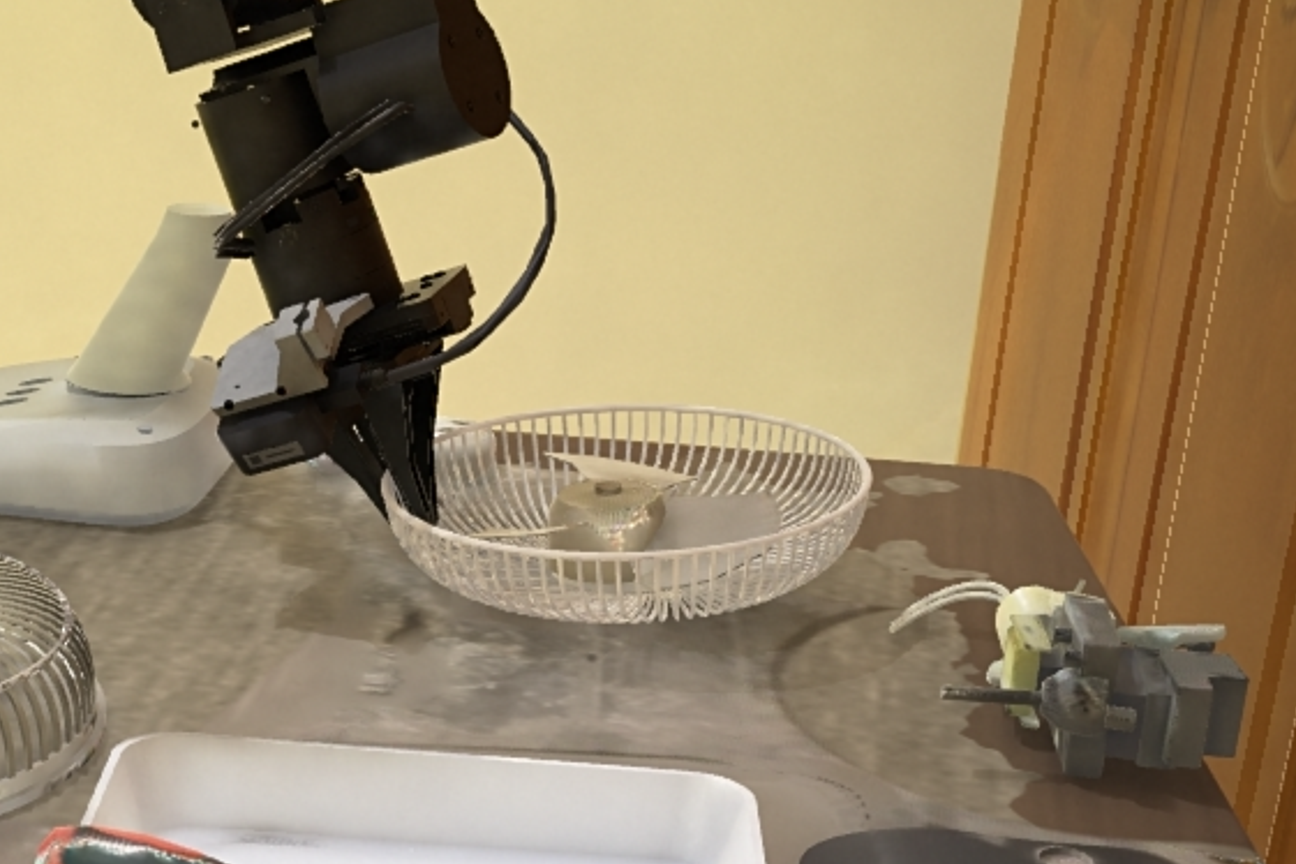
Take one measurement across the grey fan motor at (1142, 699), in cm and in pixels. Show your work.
Physical span ≈ 9.1 cm
Edge pixels: (1003, 653), (1240, 732)
Span in pixels = √((1240 − 1003)² + (732 − 653)²) = 250 px
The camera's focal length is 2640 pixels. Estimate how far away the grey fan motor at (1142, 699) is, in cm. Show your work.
Distance = focal length × physical span / span in pixels = 2640 × 9.1 / 250 = 96.1 cm
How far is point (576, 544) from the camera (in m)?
1.113
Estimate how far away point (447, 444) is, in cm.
125.1
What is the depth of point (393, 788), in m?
0.893
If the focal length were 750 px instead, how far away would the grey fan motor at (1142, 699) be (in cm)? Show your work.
Distance = focal length × physical span / span in pixels = 750 × 9.1 / 250 = 27.3 cm
